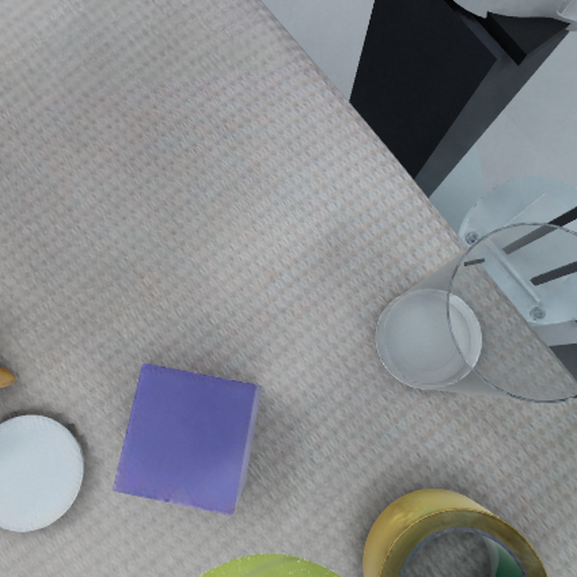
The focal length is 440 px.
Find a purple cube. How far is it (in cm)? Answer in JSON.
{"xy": [200, 466], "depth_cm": 24.7}
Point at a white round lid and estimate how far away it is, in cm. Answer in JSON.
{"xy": [8, 481], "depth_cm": 30.0}
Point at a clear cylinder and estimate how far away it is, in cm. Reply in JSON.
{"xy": [505, 302], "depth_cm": 27.1}
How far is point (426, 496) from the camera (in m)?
0.295
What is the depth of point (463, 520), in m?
0.264
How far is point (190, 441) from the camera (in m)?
0.248
